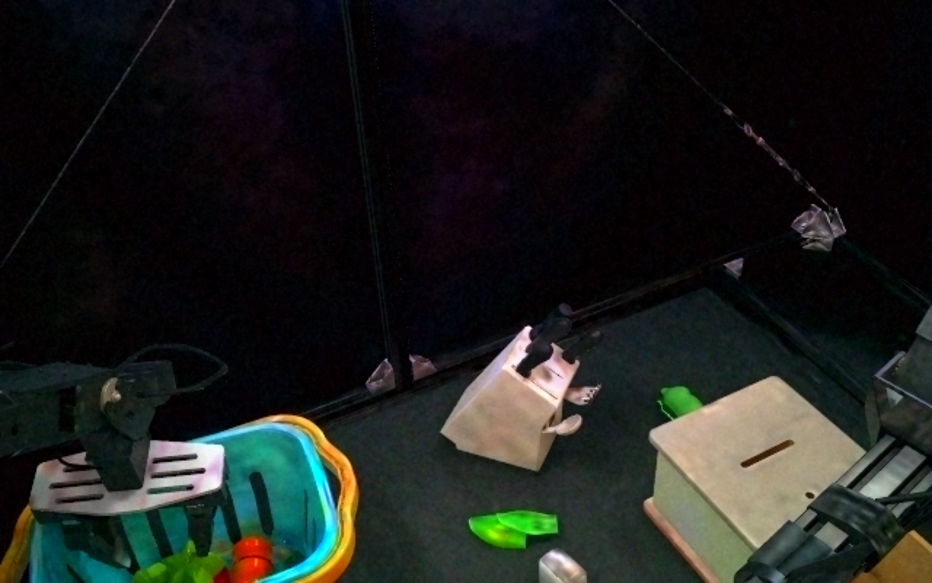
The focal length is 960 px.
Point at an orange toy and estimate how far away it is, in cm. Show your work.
Position in the image: (265, 553)
Edges: (231, 550), (272, 553)
Apparent size = √((272 - 231)² + (553 - 550)²) = 41 px
True size ≈ 3.7 cm
Distance = focal length · true size / apparent size = 960 · 3.7 / 41 = 86.6 cm
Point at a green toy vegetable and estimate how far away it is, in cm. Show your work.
Position in the image: (484, 529)
Edges: (470, 517), (525, 548)
Apparent size = √((525 - 470)² + (548 - 517)²) = 63 px
True size ≈ 6.1 cm
Distance = focal length · true size / apparent size = 960 · 6.1 / 63 = 93.0 cm
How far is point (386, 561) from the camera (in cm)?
90.3
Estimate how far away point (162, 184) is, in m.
0.823
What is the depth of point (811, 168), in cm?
121.0
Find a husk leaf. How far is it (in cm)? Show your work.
Position in the image: (529, 518)
Edges: (499, 522), (557, 522)
Apparent size = 557 - 499 = 58 px
True size ≈ 5.5 cm
Distance = focal length · true size / apparent size = 960 · 5.5 / 58 = 91.0 cm
